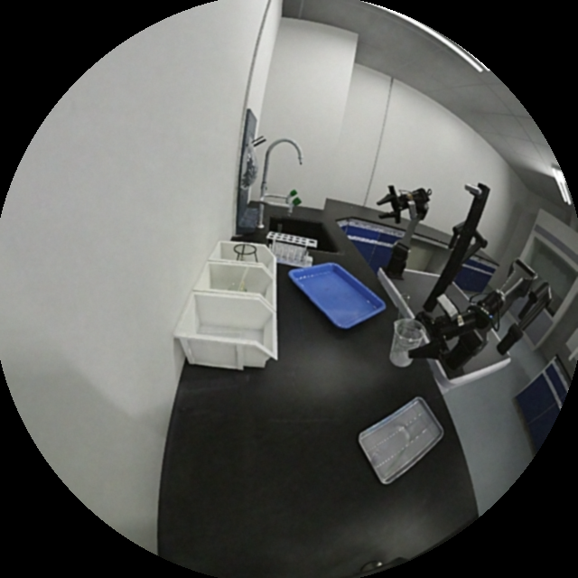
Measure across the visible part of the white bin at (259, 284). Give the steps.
Actual size ~ 24.4 cm
Edge pixels: (201, 271), (276, 290)
Apparent size = sqrt((276 - 201)**2 + (290 - 271)**2) = 77 px
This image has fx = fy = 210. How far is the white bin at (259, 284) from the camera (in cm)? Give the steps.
Depth = focal length * actual size / apparent size = 210 * 24.4 / 77 = 66.5 cm
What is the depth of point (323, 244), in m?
1.47
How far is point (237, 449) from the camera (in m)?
0.32
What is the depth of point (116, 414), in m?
0.17
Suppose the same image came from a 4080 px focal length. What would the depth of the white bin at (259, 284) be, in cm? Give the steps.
Depth = focal length * actual size / apparent size = 4080 * 24.4 / 77 = 1292.9 cm
